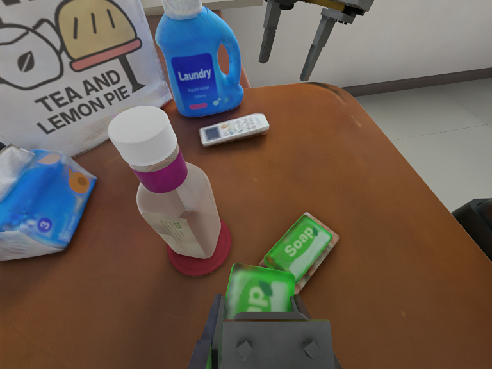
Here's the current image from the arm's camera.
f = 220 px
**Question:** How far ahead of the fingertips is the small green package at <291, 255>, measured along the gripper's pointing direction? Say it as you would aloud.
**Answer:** Eleven centimetres

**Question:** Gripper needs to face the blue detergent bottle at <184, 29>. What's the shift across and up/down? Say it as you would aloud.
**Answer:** Left by ten centimetres; up by thirty-one centimetres

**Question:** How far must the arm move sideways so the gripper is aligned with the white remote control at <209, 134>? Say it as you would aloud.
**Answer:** Left by eight centimetres

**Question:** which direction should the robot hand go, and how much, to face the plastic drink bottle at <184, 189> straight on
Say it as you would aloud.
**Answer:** Left by six centimetres; up by seven centimetres

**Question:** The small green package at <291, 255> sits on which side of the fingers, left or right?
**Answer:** Right

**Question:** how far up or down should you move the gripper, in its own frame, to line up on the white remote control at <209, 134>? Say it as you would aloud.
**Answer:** Up by fifteen centimetres

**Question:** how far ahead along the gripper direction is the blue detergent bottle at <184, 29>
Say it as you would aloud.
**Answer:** Twenty-three centimetres

